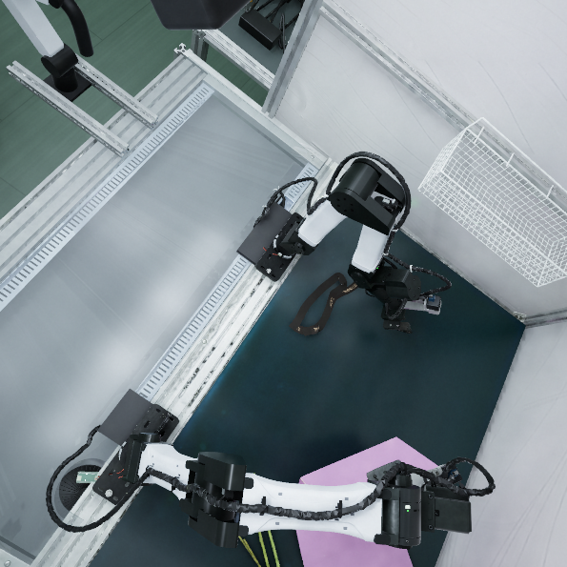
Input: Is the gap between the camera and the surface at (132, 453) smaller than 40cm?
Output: No
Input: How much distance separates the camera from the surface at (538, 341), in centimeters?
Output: Roughly 124.9cm from the viewpoint.
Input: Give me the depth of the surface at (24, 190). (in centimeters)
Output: About 167.9cm from the camera.
